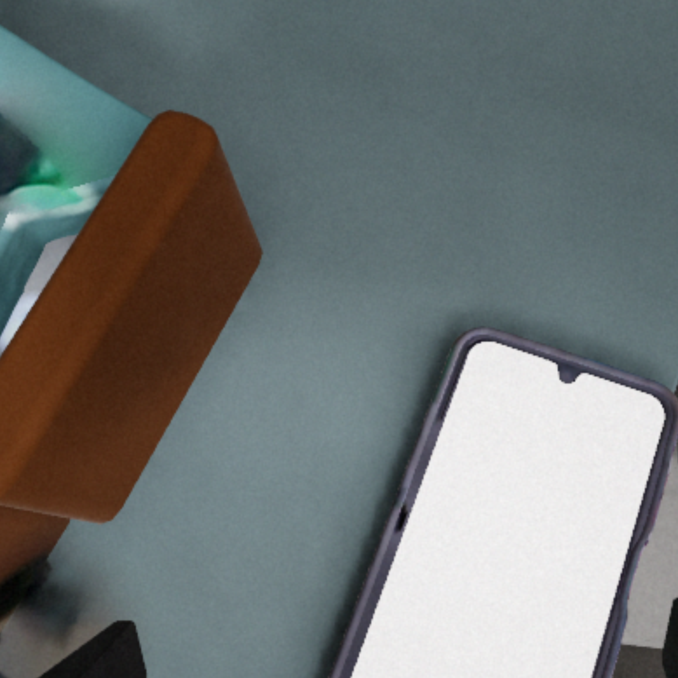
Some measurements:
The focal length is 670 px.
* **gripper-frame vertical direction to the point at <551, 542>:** down
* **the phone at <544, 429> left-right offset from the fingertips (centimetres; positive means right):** +5.3
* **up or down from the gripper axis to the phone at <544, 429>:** down
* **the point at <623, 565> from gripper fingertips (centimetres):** 12.5
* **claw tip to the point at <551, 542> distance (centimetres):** 11.5
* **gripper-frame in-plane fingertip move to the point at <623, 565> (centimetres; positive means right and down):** (+7.5, +5.3)
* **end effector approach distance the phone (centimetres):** 11.4
